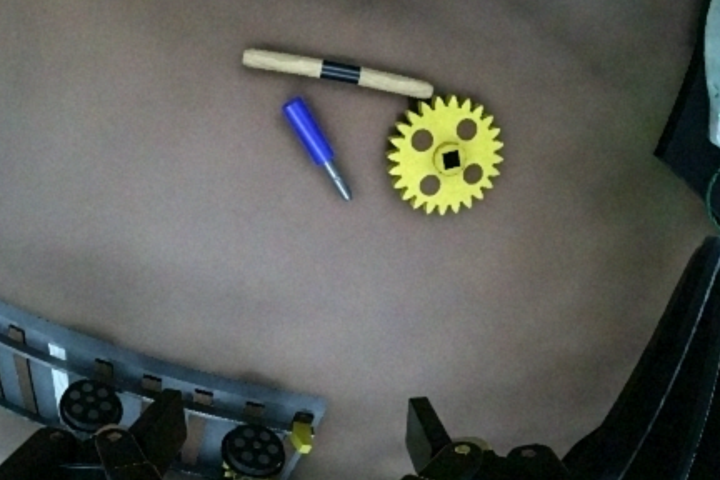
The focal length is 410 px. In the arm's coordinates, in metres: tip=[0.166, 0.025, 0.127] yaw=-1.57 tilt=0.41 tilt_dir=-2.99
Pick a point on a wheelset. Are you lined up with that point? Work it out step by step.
Wheelset: at (257, 447)
Spot straight below the gripper: (295, 255)
Error right in the image ≈ -0.035 m
Error up in the image ≈ -0.146 m
Image right, in the arm's axes = (cos(yaw), sin(yaw)) = (cos(-1.57), sin(-1.57)) = (0.001, -1.000)
Image up, in the arm's axes = (-sin(yaw), cos(yaw)) = (1.000, 0.001)
Move = error right * image right + error up * image up = -0.035 * (0.001, -1.000) + (-0.146) * (1.000, 0.001) = (-0.146, 0.035) m
Target = tip + move = (0.166, 0.025) + (-0.146, 0.035) = (0.020, 0.060) m
Distance to move = sqrt((-0.146)^2 + 0.035^2) = 0.150 m
Lined up (within 0.02 m)? 0.150 >= 0.02, so no
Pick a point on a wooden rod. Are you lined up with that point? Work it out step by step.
Wooden rod: at (282, 62)
Spot straight below the gripper: (295, 255)
Error right in the image ≈ -0.006 m
Error up in the image ≈ 0.125 m
Image right, in the arm's axes = (cos(yaw), sin(yaw)) = (cos(-1.57), sin(-1.57)) = (0.001, -1.000)
Image up, in the arm's axes = (-sin(yaw), cos(yaw)) = (1.000, 0.001)
Move = error right * image right + error up * image up = -0.006 * (0.001, -1.000) + 0.125 * (1.000, 0.001) = (0.125, 0.006) m
Target = tip + move = (0.166, 0.025) + (0.125, 0.006) = (0.291, 0.031) m
Distance to move = sqrt(0.125^2 + 0.006^2) = 0.125 m
Lined up (within 0.02 m)? 0.125 >= 0.02, so no
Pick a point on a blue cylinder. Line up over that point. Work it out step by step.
Blue cylinder: at (312, 137)
Spot straight below the gripper: (295, 255)
Error right in the image ≈ 0.011 m
Error up in the image ≈ 0.082 m
Image right, in the arm's axes = (cos(yaw), sin(yaw)) = (cos(-1.57), sin(-1.57)) = (0.001, -1.000)
Image up, in the arm's axes = (-sin(yaw), cos(yaw)) = (1.000, 0.001)
Move = error right * image right + error up * image up = 0.011 * (0.001, -1.000) + 0.082 * (1.000, 0.001) = (0.082, -0.011) m
Target = tip + move = (0.166, 0.025) + (0.082, -0.011) = (0.248, 0.014) m
Distance to move = sqrt(0.082^2 + (-0.011)^2) = 0.083 m
Lined up to begin with (within 0.02 m)? 0.083 >= 0.02, so no
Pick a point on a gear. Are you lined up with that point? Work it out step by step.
Gear: at (470, 154)
Spot straight below the gripper: (295, 255)
Error right in the image ≈ 0.107 m
Error up in the image ≈ 0.074 m
Image right, in the arm's axes = (cos(yaw), sin(yaw)) = (cos(-1.57), sin(-1.57)) = (0.001, -1.000)
Image up, in the arm's axes = (-sin(yaw), cos(yaw)) = (1.000, 0.001)
Move = error right * image right + error up * image up = 0.107 * (0.001, -1.000) + 0.074 * (1.000, 0.001) = (0.074, -0.107) m
Target = tip + move = (0.166, 0.025) + (0.074, -0.107) = (0.240, -0.082) m
Distance to move = sqrt(0.074^2 + (-0.107)^2) = 0.130 m
Lined up (within 0.02 m)? 0.130 >= 0.02, so no
